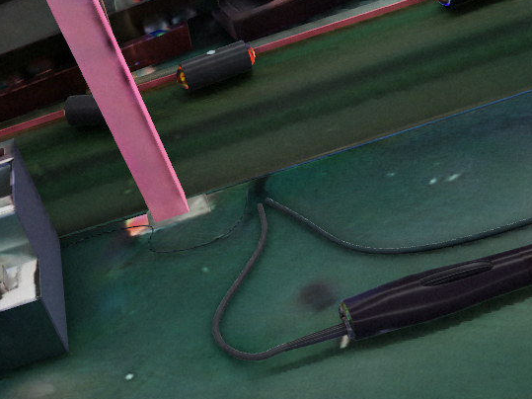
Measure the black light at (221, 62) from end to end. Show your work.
True span: about 11.5 cm
Opposite edges: (176, 79), (253, 51)
Span in pixels = sqrt((253 - 176)^2 + (79 - 51)^2) = 82 px
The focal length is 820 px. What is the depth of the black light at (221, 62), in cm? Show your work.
Distance = focal length * true span / span in pixels = 820 * 11.5 / 82 = 115.0 cm
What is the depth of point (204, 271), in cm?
87.0
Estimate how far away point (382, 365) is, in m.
0.71
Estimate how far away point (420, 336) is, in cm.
72.5
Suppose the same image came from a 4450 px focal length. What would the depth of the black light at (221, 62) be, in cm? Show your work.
Distance = focal length * true span / span in pixels = 4450 * 11.5 / 82 = 624.1 cm
